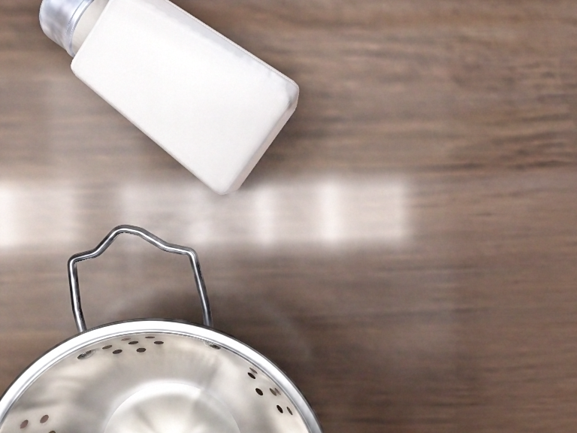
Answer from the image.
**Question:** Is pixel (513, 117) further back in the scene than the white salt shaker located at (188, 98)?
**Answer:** yes

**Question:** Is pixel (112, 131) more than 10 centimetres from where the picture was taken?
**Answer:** yes

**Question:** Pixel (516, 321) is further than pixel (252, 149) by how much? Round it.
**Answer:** The gap is 4 centimetres.

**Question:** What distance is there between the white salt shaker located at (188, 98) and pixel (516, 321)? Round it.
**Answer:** My estimate is 13 centimetres.

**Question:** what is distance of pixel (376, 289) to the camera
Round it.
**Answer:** Around 21 centimetres.

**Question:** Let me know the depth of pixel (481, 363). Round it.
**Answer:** Somewhere near 21 centimetres.

